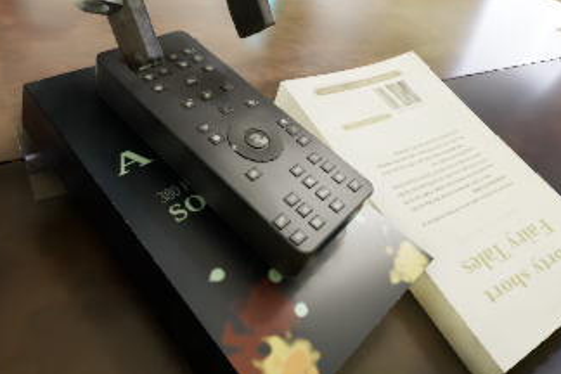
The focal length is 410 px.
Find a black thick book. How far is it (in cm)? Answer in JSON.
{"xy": [302, 340], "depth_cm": 15.8}
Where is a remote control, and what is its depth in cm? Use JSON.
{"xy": [295, 217], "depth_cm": 16.6}
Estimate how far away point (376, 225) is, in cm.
20.7
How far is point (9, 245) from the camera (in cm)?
18.2
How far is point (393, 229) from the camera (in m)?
0.208
